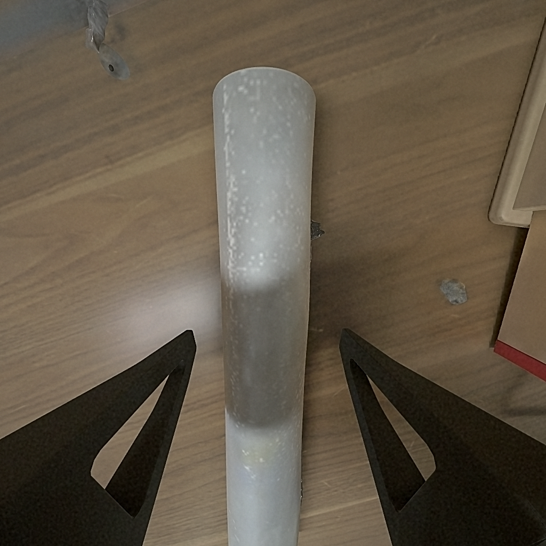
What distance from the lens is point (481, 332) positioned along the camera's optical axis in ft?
0.457

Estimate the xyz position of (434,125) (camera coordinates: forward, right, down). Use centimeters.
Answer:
(11.5, 9.1, -8.3)

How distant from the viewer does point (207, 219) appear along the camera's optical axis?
12.2 cm

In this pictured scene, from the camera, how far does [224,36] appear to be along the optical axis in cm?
10.5

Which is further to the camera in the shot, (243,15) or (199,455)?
(199,455)

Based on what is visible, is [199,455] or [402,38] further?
[199,455]

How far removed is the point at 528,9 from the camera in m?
0.106

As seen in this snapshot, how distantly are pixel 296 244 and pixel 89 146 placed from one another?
0.424ft

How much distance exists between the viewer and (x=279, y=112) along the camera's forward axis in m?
0.072

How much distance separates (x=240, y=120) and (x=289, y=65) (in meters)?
0.069

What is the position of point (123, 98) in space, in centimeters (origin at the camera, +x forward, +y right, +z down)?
(10.9, -8.0, -9.4)

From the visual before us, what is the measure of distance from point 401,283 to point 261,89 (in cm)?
12.7

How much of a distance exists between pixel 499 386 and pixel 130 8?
322 mm

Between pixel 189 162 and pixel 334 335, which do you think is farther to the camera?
pixel 334 335

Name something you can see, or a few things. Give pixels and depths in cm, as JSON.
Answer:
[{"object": "long whitish cylinder", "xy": [270, 353], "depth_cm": 8.8}]

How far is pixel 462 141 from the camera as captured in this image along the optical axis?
117 millimetres

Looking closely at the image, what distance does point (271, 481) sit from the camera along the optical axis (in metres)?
0.102

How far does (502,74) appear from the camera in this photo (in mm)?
111
